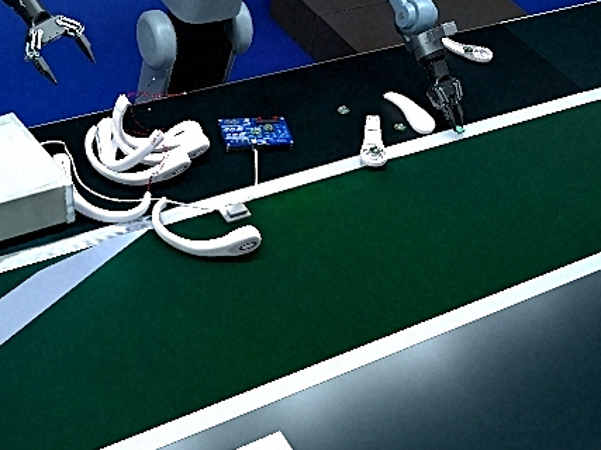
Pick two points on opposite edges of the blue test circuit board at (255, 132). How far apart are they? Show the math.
Actual size ~ 17.0 cm
Opposite edges: (221, 134), (289, 132)
Size in pixels = sqrt((289 - 221)**2 + (134 - 132)**2) = 68 px
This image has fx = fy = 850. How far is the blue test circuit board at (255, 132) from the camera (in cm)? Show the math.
Depth = focal length * actual size / size in pixels = 850 * 17.0 / 68 = 212.5 cm
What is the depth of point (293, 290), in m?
1.760
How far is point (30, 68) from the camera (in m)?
3.392
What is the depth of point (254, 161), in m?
2.013
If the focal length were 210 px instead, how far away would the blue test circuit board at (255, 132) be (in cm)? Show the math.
Depth = focal length * actual size / size in pixels = 210 * 17.0 / 68 = 52.5 cm
